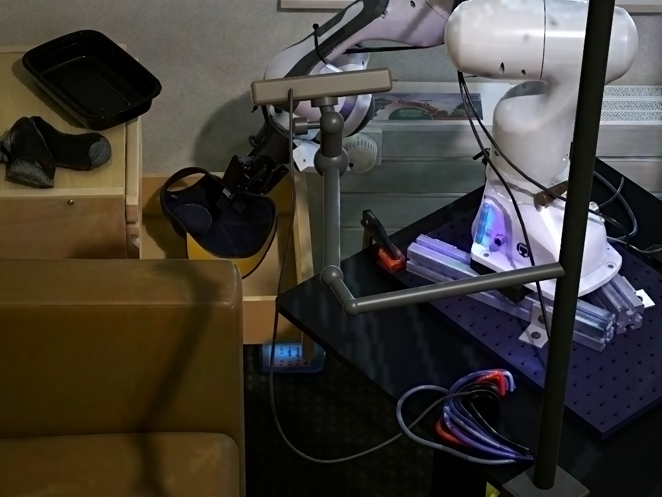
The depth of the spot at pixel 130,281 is 3.38 meters.
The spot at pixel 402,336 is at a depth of 3.23 meters.
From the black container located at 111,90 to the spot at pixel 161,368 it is 0.51 meters.
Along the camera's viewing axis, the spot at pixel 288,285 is 3.83 meters out.
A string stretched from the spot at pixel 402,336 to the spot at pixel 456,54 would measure 0.43 meters.
